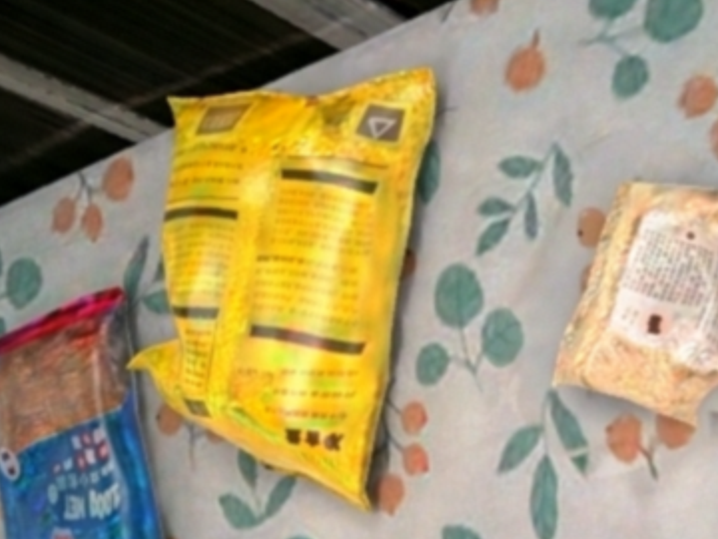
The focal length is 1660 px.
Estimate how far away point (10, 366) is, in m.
1.02
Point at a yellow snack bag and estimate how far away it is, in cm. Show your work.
Position in the image: (250, 210)
Endpoints: (245, 451), (302, 95)
Size in the image = √((302 − 245)² + (451 − 95)²) = 361 px
Real size ≈ 19.9 cm
Distance = focal length × real size / size in the image = 1660 × 19.9 / 361 = 91.5 cm
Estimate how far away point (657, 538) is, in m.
0.81
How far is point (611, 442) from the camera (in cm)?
83.1
